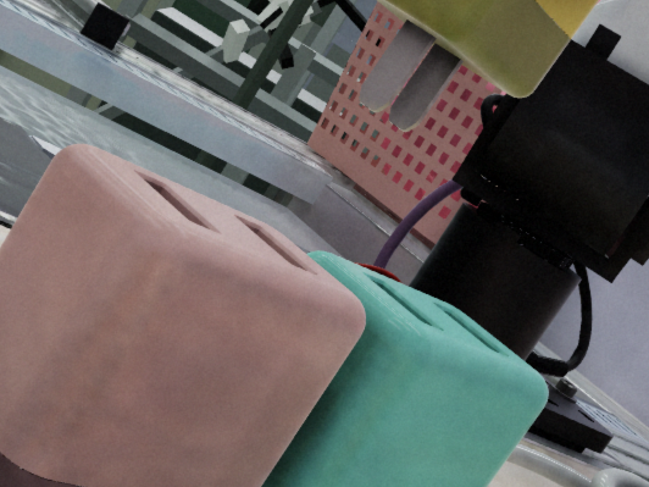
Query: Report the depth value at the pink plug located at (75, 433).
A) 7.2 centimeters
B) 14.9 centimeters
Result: B
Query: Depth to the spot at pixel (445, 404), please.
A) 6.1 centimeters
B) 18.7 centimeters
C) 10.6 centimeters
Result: B
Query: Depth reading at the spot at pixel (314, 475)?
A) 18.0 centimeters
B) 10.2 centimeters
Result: A
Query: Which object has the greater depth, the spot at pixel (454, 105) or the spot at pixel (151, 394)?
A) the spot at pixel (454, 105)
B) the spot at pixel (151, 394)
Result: A
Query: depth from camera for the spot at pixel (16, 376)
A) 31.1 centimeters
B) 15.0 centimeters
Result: B
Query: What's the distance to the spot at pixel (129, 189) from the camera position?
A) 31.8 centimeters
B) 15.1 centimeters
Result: B
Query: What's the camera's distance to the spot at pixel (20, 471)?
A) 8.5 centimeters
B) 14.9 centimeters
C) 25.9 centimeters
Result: B
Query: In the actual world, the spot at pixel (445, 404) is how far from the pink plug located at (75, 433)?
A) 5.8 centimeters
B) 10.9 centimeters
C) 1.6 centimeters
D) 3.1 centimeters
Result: A
